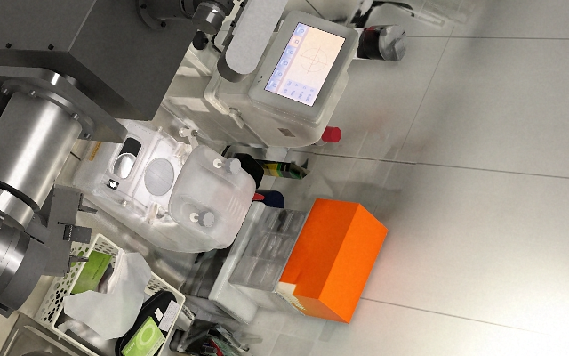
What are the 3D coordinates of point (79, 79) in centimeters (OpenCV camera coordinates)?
(-27.0, -13.0, 175.7)

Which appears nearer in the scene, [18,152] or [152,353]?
[18,152]

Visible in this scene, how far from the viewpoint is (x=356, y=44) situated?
8.057ft

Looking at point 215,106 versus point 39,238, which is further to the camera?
point 215,106

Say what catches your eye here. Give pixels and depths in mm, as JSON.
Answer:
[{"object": "translucent drawer organiser", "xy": [267, 246], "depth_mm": 2691}, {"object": "white perforated basket", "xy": [47, 302], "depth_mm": 2515}, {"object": "white tissue paper", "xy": [128, 271], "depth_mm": 2537}]

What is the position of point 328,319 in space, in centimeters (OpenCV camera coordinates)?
(8.7, 27.8, 263.0)

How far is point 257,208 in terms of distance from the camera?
8.997ft

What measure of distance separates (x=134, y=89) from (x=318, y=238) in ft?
3.000

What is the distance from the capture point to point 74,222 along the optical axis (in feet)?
7.385

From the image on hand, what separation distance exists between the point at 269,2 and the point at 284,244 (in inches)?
40.56

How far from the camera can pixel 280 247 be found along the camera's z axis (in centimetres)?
266.6

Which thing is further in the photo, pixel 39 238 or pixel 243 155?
pixel 243 155

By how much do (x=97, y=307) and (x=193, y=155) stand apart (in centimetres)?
33.7

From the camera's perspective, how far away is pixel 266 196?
283.1 cm

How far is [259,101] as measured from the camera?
7.894 feet

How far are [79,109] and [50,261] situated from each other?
0.527m

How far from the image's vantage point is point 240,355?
2696 millimetres

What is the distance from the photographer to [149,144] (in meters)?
2.510
